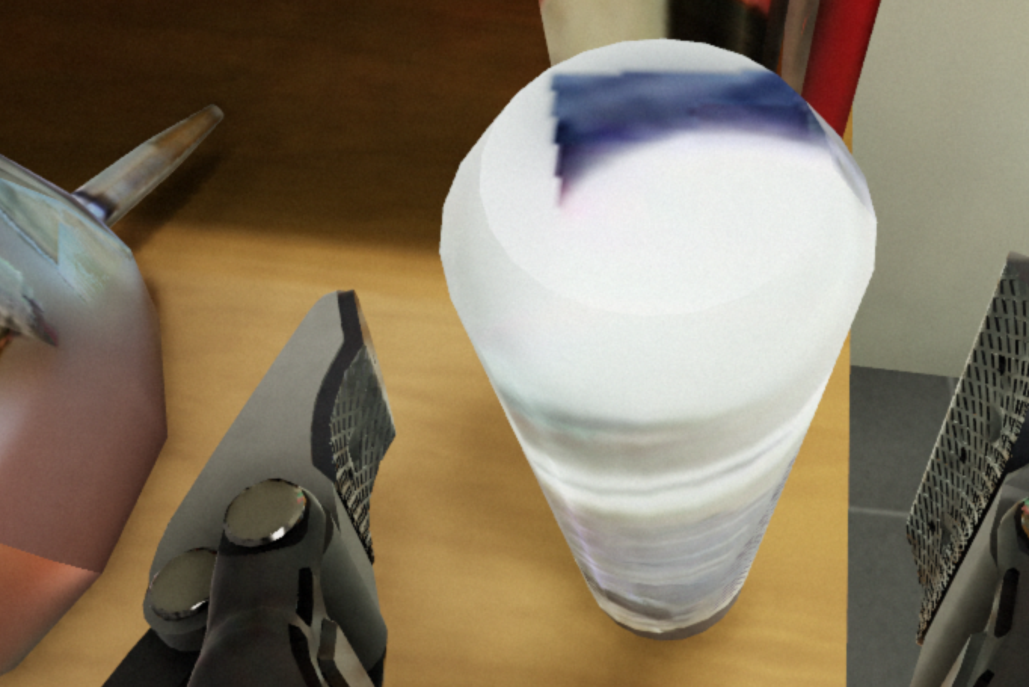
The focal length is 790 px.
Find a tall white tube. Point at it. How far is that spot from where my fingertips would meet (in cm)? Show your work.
Where the fingertips would meet: at (664, 290), depth ≈ 13.2 cm
Tall white tube: at (651, 420), depth ≈ 8.5 cm
Forward = object depth - fingertip depth = 8.5 - 13.2 = -4.7 cm
Right of the fingertips ≈ -0.3 cm
Down from the fingertips ≈ 1.4 cm
Straight-line distance = sqrt(forward^2 + right^2 + down^2) = sqrt((-4.7)^2 + (-0.3)^2 + 1.4^2) = 4.9 cm
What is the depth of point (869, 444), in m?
1.12
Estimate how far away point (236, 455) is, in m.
0.10
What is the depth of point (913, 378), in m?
1.17
